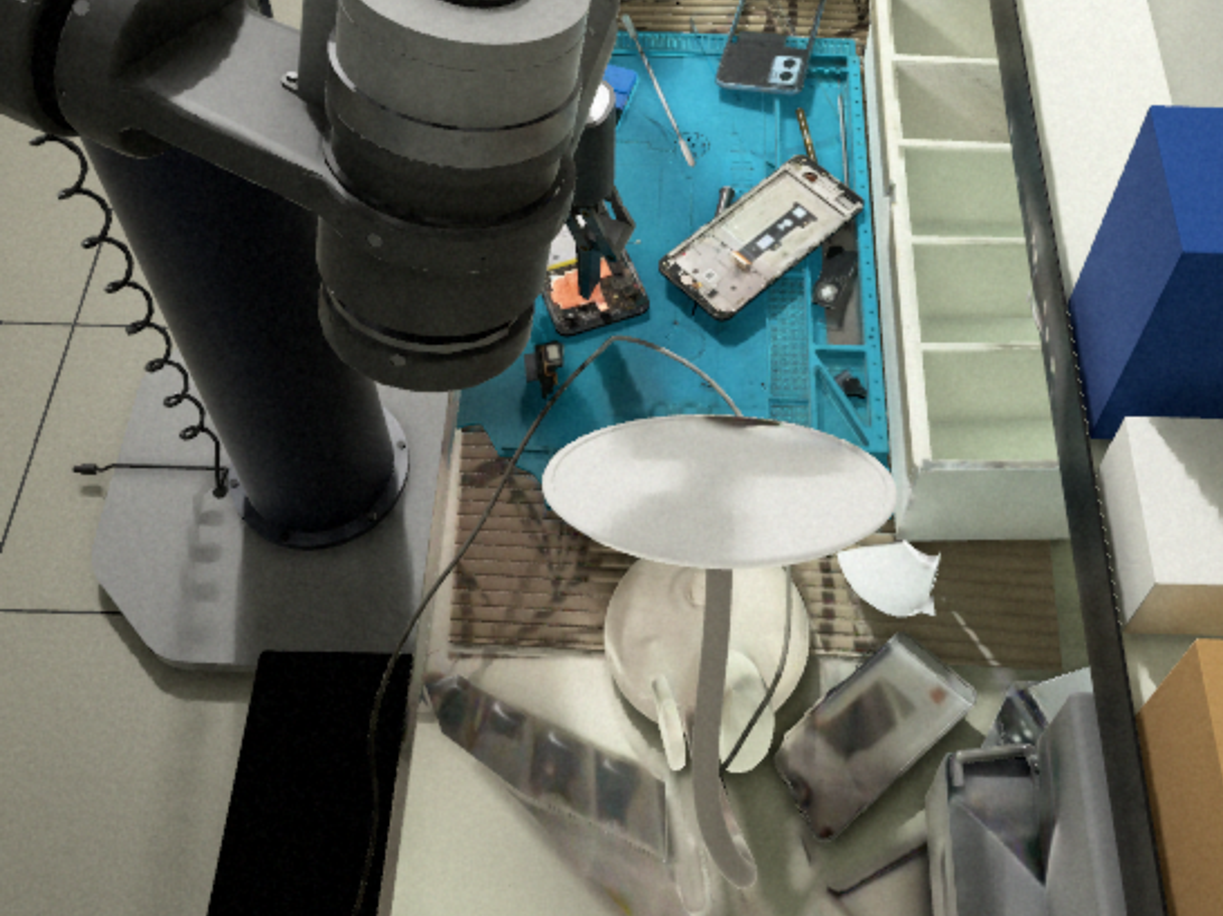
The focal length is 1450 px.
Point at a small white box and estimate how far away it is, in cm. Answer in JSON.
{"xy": [1217, 505], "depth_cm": 69.8}
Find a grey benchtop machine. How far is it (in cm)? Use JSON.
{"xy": [1000, 802], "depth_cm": 78.4}
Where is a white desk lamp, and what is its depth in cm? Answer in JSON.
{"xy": [724, 610], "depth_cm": 73.8}
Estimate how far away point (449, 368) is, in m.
0.485
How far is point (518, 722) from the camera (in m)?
0.890
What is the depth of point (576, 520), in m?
0.696
